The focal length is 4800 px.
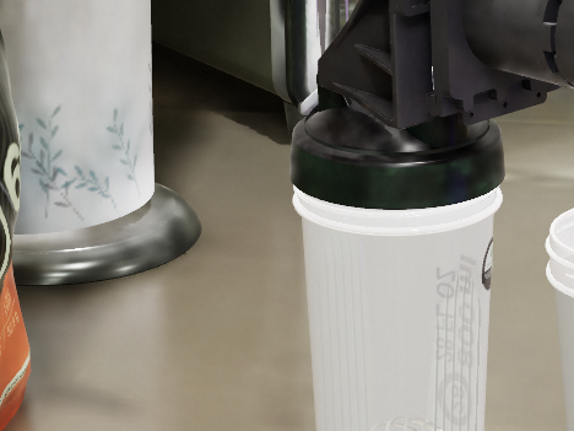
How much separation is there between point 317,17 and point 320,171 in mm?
599

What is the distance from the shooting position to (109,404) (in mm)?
2369

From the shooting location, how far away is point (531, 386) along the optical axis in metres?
2.380

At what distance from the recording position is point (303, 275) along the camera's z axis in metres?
2.534

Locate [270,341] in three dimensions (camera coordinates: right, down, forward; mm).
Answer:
(-8, 64, 2444)

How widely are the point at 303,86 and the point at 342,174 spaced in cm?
61.2

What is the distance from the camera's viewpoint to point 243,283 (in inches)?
99.44

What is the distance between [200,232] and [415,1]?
22.35 inches

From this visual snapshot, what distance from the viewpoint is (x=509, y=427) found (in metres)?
2.329

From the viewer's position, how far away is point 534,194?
264.7cm

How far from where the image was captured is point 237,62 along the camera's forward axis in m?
2.753

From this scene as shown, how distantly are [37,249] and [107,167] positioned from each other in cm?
5.7

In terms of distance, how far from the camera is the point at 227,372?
7.892 feet

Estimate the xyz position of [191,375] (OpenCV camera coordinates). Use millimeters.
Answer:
(-48, 80, 2403)

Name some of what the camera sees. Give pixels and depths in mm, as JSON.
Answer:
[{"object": "bigger cup", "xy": [415, 298], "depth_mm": 2117}]
